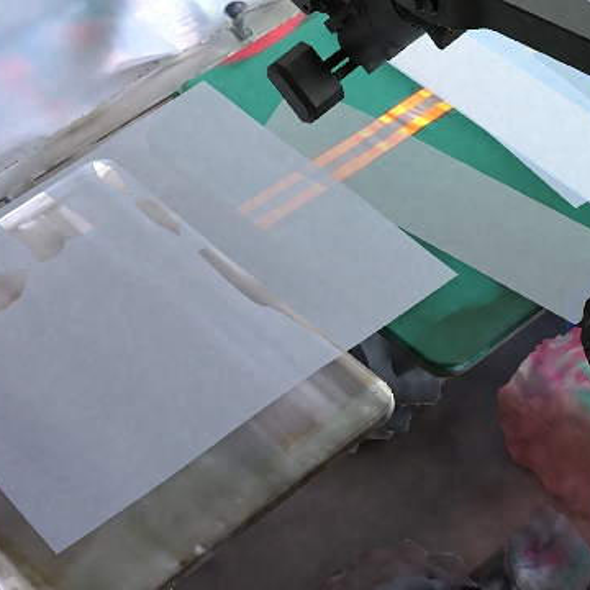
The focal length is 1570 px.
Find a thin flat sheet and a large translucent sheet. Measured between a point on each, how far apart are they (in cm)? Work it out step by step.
Thin flat sheet: at (520, 249), depth ~ 161.8 cm
Large translucent sheet: at (117, 369), depth ~ 160.9 cm
Gap in the image plane ~ 43.2 cm
Depth gap = 161.8 - 160.9 = 0.9 cm
Straight-line distance = sqrt(gap in the image plane**2 + depth gap**2) = sqrt(43.2**2 + 0.9**2) = 43.2 cm
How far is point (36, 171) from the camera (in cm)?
187.6
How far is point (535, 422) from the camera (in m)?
2.314
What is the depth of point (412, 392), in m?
2.400
